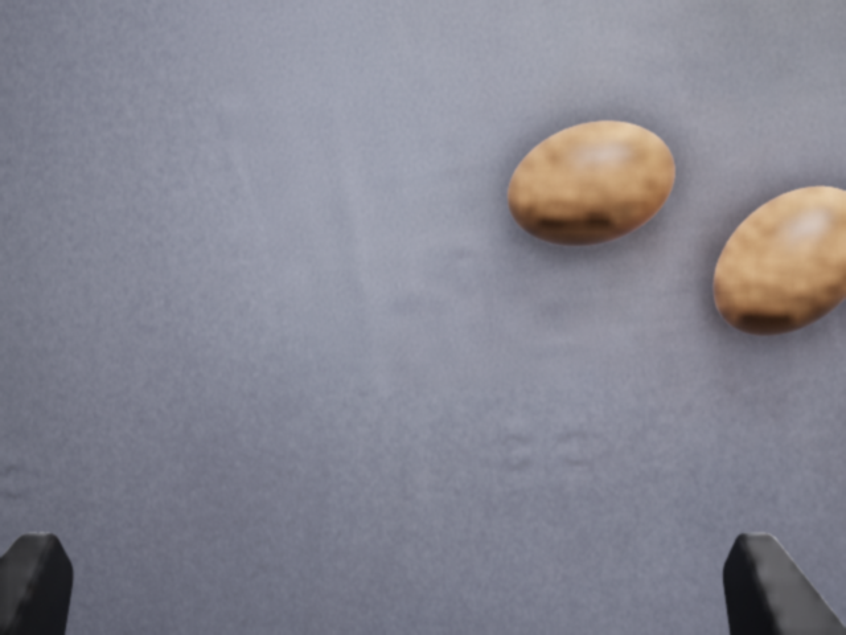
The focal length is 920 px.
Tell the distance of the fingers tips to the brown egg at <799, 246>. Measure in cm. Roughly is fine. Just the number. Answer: 23
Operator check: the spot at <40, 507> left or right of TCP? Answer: left
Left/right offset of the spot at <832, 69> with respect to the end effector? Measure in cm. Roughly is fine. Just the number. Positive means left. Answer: -16
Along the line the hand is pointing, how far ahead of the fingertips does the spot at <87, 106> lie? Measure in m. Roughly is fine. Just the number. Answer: 0.26
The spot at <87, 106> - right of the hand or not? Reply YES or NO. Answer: NO
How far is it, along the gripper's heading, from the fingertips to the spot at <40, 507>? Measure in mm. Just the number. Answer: 151
